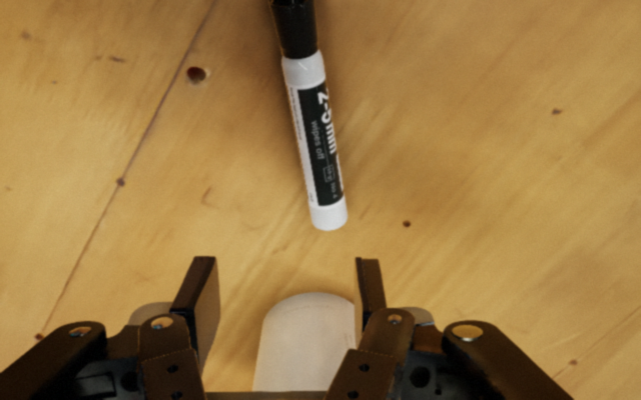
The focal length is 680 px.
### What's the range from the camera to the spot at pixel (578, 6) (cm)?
28.6 centimetres

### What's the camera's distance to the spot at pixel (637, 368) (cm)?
44.4 centimetres

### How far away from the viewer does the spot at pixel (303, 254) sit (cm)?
36.4 centimetres

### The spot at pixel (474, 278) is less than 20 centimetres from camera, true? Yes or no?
No

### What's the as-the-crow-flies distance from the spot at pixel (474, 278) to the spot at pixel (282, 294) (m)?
0.109 metres

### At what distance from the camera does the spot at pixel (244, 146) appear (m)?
0.319 metres

